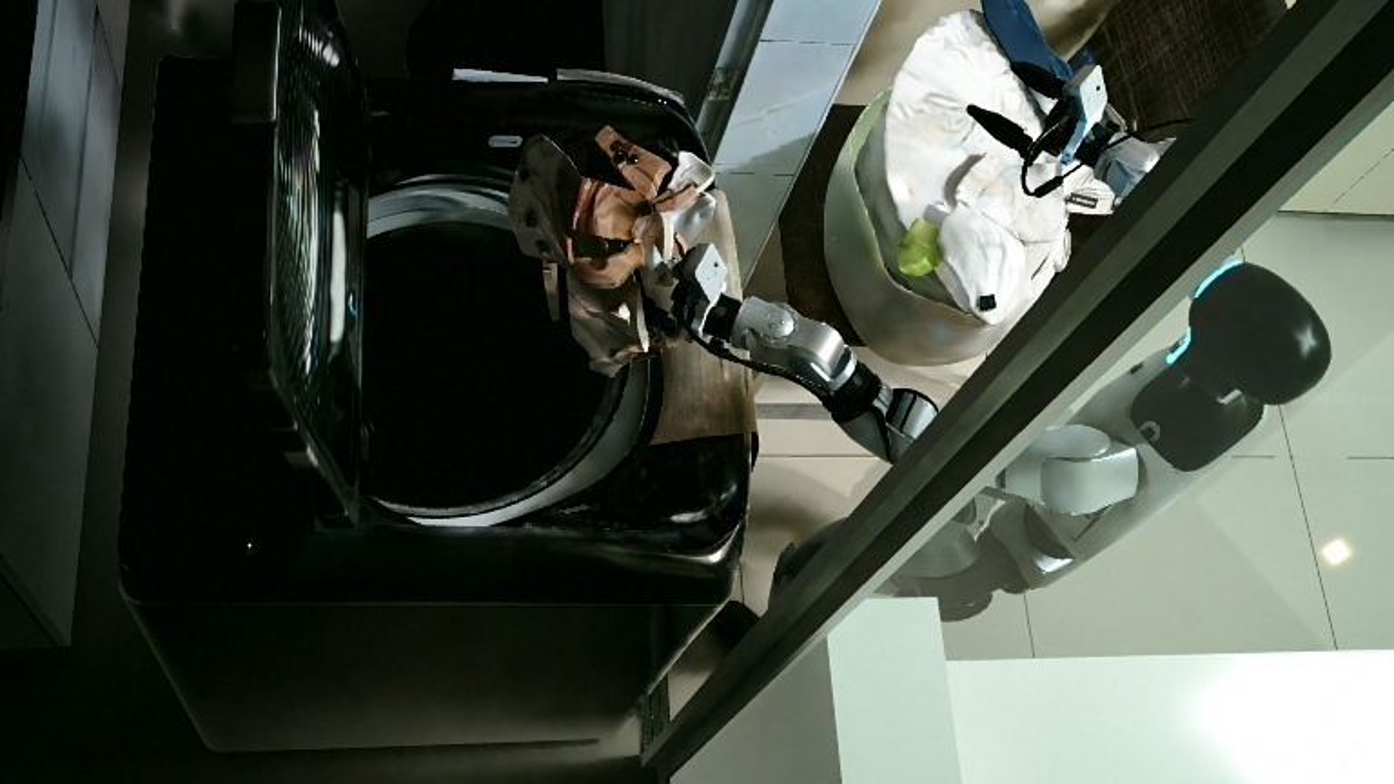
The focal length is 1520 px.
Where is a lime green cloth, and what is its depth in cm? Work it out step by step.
Pixel: (917, 245)
Opposite edges: (916, 219), (922, 273)
Size in the image = sqrt((922 - 916)^2 + (273 - 219)^2) = 54 px
True size: about 7.3 cm
Depth = focal length * true size / size in the image = 1520 * 7.3 / 54 = 205.5 cm
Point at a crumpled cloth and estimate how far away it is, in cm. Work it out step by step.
Pixel: (556, 222)
Opposite edges: (508, 218), (671, 271)
Size in the image = sqrt((671 - 508)^2 + (271 - 218)^2) = 171 px
True size: about 18.2 cm
Depth = focal length * true size / size in the image = 1520 * 18.2 / 171 = 161.8 cm
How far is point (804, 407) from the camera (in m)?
2.73
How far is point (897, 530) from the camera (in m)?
1.30
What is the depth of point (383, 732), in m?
2.22
